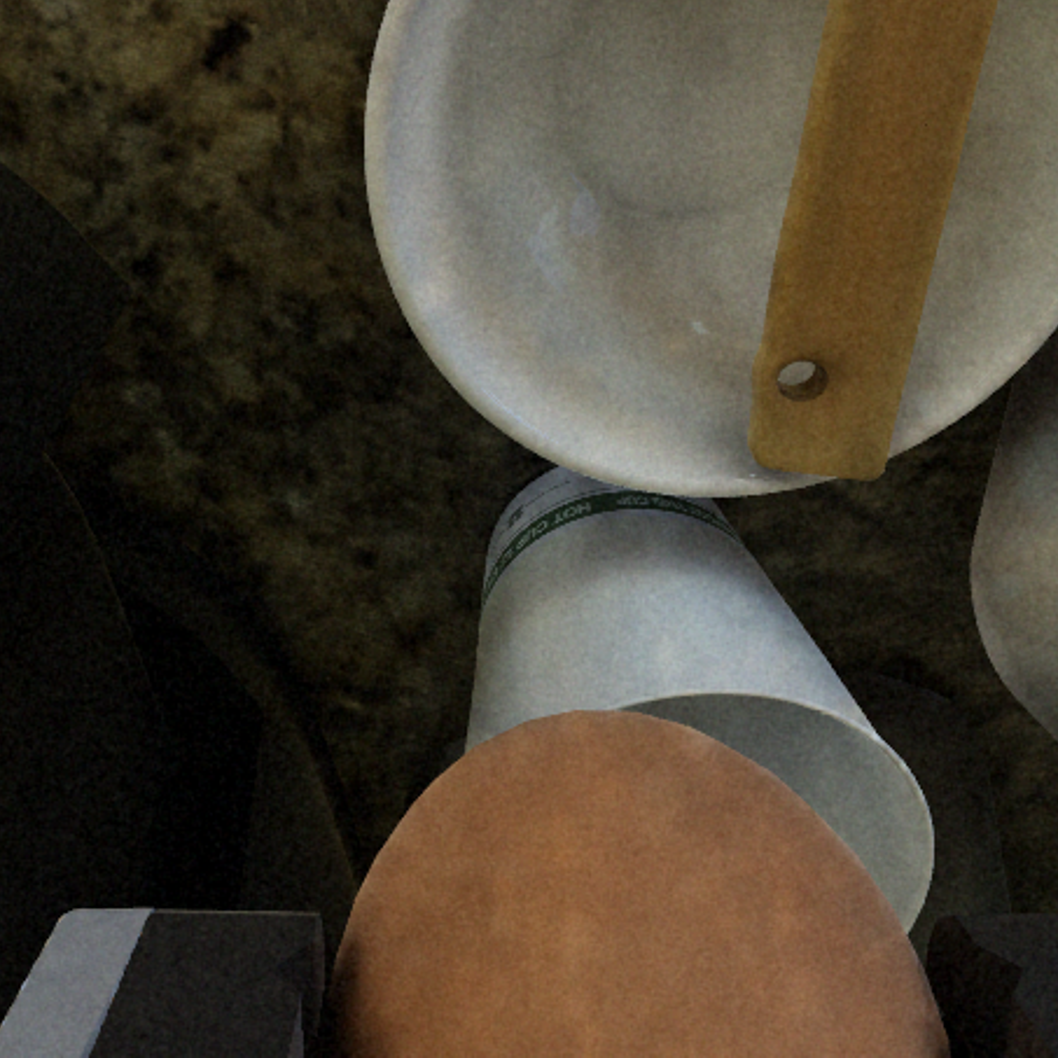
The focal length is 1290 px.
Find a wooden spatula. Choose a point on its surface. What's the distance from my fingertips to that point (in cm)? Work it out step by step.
Where the fingertips would meet: at (621, 1000), depth ≈ 7.9 cm
Wooden spatula: at (823, 293), depth ≈ 21.5 cm
Forward = object depth − fingertip depth = 21.5 − 7.9 = 13.6 cm
Right of the fingertips ≈ 5.1 cm
Down from the fingertips ≈ -6.5 cm
Straight-line distance = √(forward² + right² + down²) = √(13.6² + 5.1² + (-6.5)²) = 15.9 cm
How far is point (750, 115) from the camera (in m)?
0.26
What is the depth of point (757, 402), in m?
0.23
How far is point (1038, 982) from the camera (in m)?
0.07
